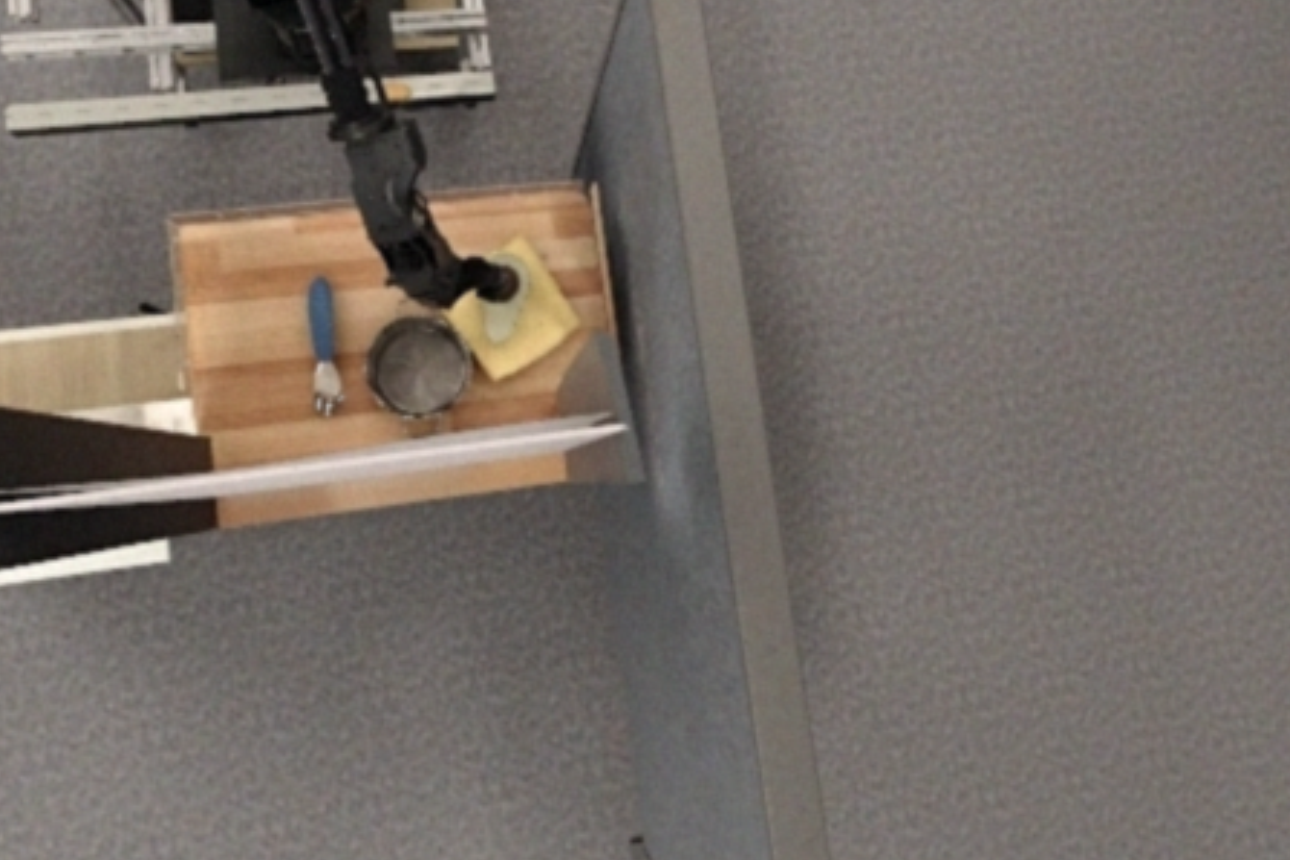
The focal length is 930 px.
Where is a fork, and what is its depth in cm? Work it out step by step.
Pixel: (318, 318)
Edge pixels: (320, 277), (329, 403)
Size in pixels = sqrt((329 - 320)**2 + (403 - 277)**2) = 126 px
Actual size ~ 12.1 cm
Depth = focal length * actual size / size in pixels = 930 * 12.1 / 126 = 89.3 cm
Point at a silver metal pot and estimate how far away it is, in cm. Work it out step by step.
Pixel: (437, 353)
Edge pixels: (375, 337), (461, 395)
Size in pixels = sqrt((461 - 375)**2 + (395 - 337)**2) = 104 px
Actual size ~ 9.8 cm
Depth = focal length * actual size / size in pixels = 930 * 9.8 / 104 = 87.6 cm
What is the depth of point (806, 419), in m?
1.585
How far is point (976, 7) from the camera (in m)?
1.733
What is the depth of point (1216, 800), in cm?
160.6
